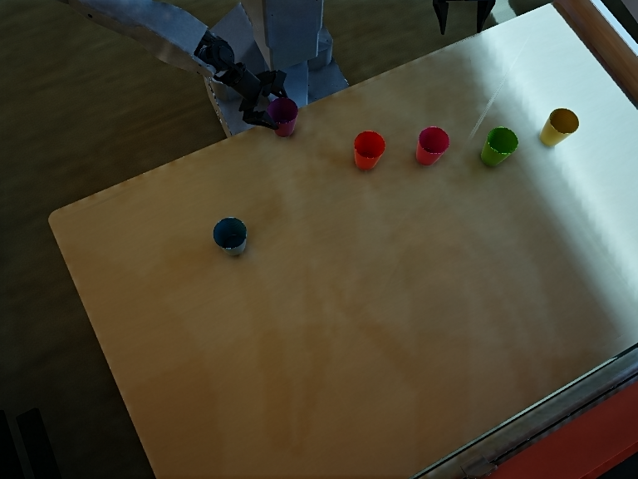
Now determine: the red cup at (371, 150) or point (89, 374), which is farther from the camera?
point (89, 374)
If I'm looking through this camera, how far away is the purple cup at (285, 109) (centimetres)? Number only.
136
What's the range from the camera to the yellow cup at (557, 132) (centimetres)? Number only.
132
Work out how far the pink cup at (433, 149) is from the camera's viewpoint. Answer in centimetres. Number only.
138
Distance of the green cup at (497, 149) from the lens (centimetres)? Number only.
139
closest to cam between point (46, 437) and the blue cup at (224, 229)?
blue cup at (224, 229)
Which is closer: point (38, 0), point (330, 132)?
point (330, 132)
